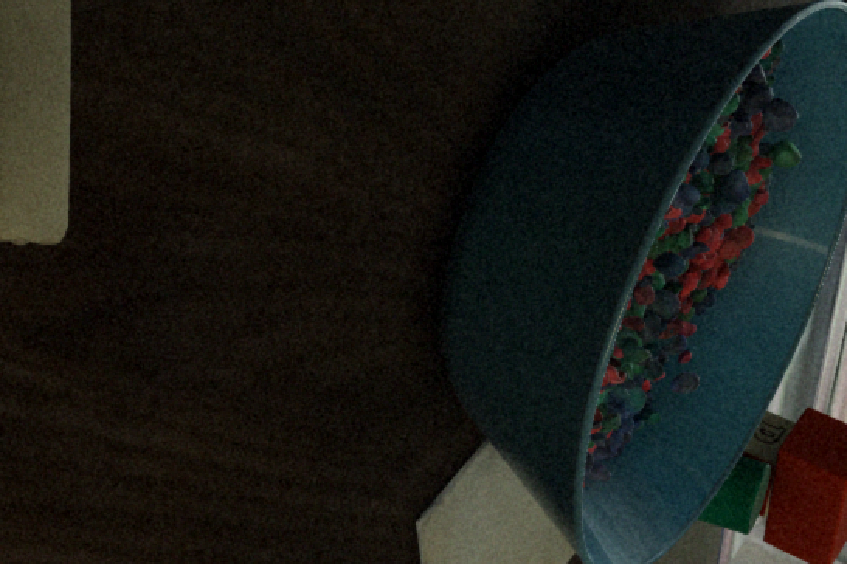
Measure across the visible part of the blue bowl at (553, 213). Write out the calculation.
Real size ~ 13.6 cm
Opposite edges: (535, 498), (743, 12)
Size in the image = sqrt((743 - 535)**2 + (498 - 12)**2) = 529 px
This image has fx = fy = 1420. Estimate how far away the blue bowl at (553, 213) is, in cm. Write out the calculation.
Distance from the camera = focal length * real size / size in the image = 1420 * 13.6 / 529 = 36.5 cm
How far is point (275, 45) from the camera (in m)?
0.29
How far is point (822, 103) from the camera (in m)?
0.44
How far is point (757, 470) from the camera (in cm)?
54.3
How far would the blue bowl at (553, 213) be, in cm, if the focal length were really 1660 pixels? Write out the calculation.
Distance from the camera = focal length * real size / size in the image = 1660 * 13.6 / 529 = 42.7 cm
